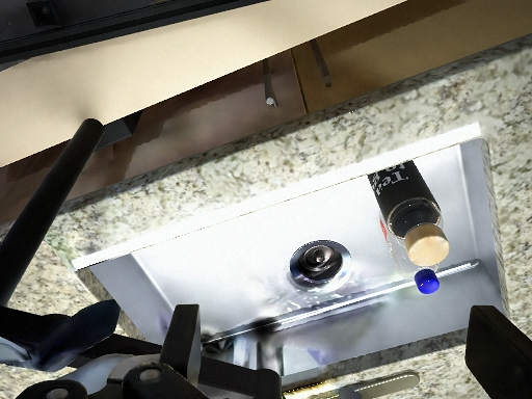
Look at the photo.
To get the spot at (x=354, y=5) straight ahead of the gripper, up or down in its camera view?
Up.
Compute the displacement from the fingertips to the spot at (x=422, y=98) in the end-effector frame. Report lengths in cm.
Right: 16.7 centimetres, up: 6.5 centimetres, forward: 38.8 centimetres.
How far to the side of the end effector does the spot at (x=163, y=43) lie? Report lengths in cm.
Left: 12.0 centimetres.
